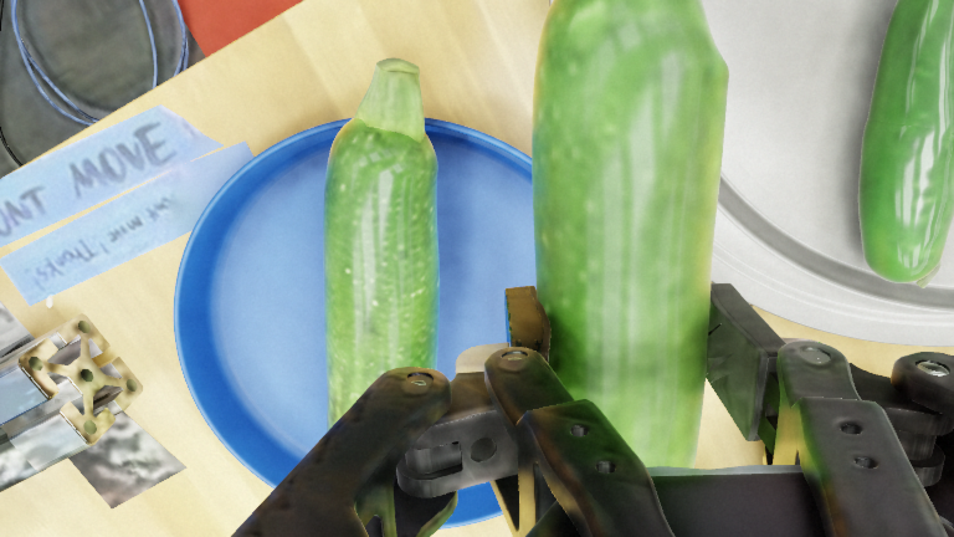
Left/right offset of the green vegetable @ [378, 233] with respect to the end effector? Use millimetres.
68 to the left
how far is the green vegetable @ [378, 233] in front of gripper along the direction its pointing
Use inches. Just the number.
2.2
